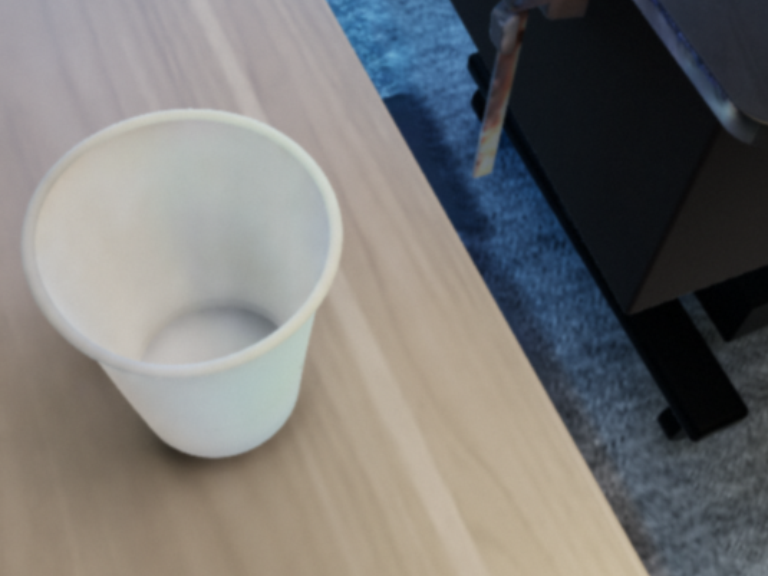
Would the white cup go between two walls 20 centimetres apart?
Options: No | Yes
Yes
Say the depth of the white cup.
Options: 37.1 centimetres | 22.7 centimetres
37.1 centimetres
